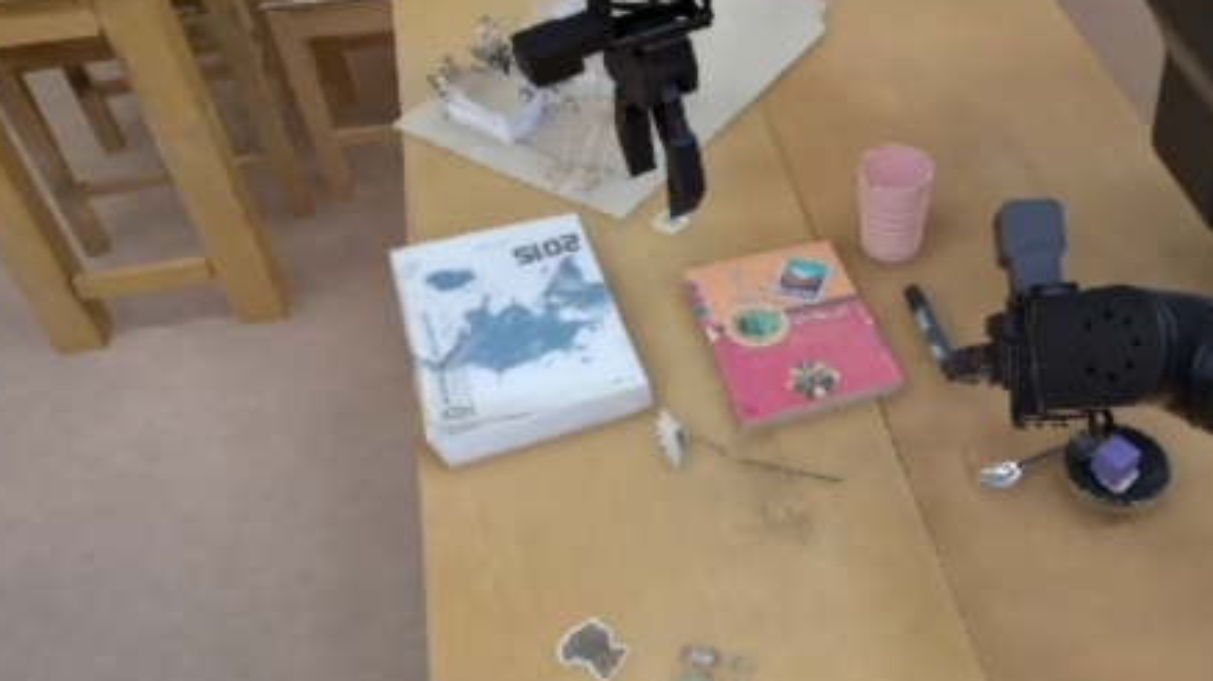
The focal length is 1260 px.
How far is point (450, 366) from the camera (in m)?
1.234
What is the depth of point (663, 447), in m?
1.195
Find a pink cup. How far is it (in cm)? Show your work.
Pixel: (904, 175)
Opposite edges: (895, 144), (895, 262)
Apparent size = 262 - 144 = 118 px
Physical size: about 12.4 cm
Distance from the camera = focal length * physical size / apparent size = 1260 * 12.4 / 118 = 132.4 cm
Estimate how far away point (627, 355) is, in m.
1.239
